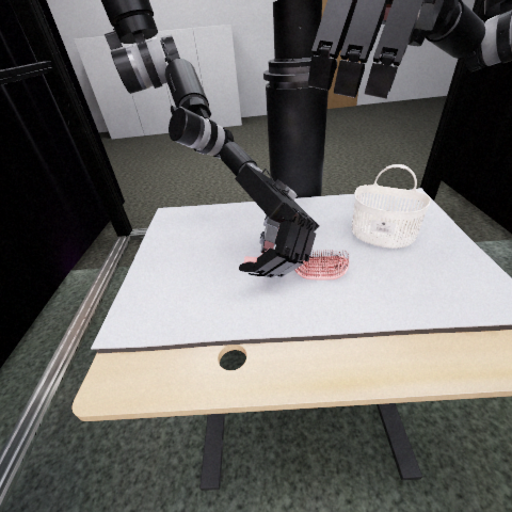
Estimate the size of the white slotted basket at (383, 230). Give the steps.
Real size ≈ 18.9 cm
Opposite edges: (373, 245), (405, 165)
Apparent size = √((405 − 373)² + (245 − 165)²) = 86 px
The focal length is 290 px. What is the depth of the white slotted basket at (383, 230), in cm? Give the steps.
Depth = focal length × real size / apparent size = 290 × 18.9 / 86 = 63.7 cm
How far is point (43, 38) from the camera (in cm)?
130.7
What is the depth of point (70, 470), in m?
0.963
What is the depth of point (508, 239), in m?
1.737
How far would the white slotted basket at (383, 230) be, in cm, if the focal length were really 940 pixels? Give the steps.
Depth = focal length × real size / apparent size = 940 × 18.9 / 86 = 206.6 cm
